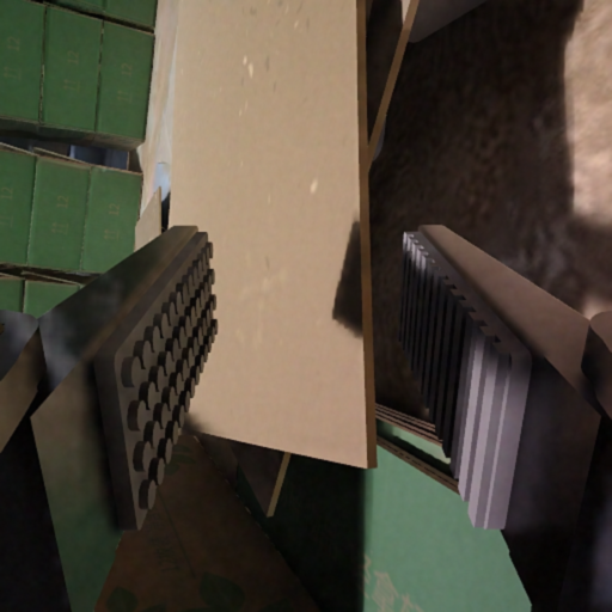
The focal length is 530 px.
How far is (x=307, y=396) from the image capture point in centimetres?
13.5

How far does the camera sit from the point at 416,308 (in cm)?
9.0

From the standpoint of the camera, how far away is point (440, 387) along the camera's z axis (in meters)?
0.074

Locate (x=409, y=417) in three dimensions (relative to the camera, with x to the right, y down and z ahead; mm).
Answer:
(43, 46, 220)

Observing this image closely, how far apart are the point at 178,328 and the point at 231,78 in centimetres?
15.5

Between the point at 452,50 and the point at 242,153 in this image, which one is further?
the point at 452,50

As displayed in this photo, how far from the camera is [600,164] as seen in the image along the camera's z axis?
0.506 feet

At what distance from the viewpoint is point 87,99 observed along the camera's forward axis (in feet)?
3.094

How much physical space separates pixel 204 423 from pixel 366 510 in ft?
0.219

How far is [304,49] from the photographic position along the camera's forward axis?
0.491 ft

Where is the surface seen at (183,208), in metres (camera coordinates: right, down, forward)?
(-0.058, -0.046, 0.253)

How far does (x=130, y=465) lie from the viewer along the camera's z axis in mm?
56

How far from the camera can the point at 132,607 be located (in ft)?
0.656

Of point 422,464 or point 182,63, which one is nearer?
point 422,464

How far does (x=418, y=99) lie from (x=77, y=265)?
0.852 metres

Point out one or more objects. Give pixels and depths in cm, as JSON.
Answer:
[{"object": "packed carton", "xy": [73, 31], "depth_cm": 91.5}]

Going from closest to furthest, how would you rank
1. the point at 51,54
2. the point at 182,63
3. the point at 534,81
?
the point at 534,81 < the point at 182,63 < the point at 51,54

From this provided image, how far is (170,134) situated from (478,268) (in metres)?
0.283
